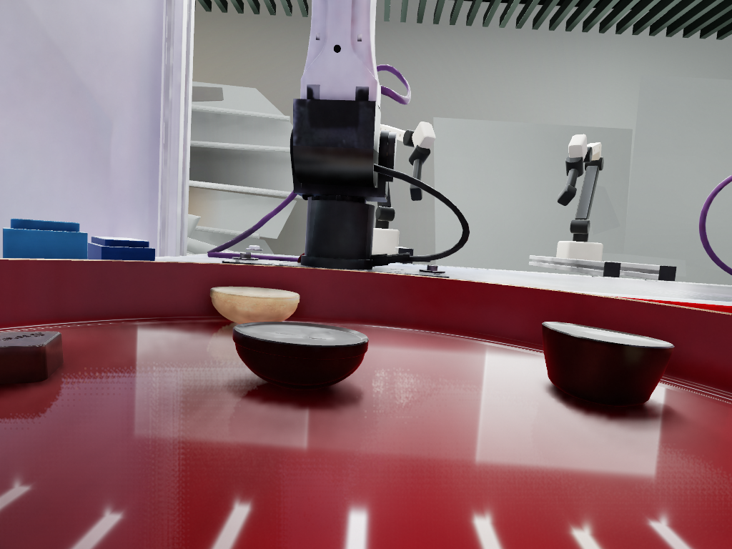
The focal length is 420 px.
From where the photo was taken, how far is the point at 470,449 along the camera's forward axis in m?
0.084

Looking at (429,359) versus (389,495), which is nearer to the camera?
(389,495)

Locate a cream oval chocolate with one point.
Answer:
(226, 304)

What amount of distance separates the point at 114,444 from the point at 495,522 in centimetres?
6.8

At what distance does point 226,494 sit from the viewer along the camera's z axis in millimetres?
65

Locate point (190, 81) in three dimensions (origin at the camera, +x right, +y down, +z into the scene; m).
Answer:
(-0.283, -0.311, 0.676)

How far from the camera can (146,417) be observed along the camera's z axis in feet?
0.294

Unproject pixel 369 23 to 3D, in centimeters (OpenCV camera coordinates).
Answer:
(0.3, -19.3, 32.1)

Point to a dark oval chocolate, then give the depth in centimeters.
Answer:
[306,364], 10.2 centimeters

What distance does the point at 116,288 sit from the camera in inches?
6.98

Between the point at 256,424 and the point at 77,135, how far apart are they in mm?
532

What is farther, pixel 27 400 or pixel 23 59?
pixel 23 59

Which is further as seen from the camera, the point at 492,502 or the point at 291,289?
the point at 291,289

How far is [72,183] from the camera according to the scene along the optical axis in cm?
47.7

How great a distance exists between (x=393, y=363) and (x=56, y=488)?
0.096 m

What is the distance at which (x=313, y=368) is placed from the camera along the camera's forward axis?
10.2 cm

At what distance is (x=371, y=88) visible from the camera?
12.88 inches

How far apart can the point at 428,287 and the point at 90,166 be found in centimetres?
49.0

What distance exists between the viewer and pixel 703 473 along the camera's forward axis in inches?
3.20
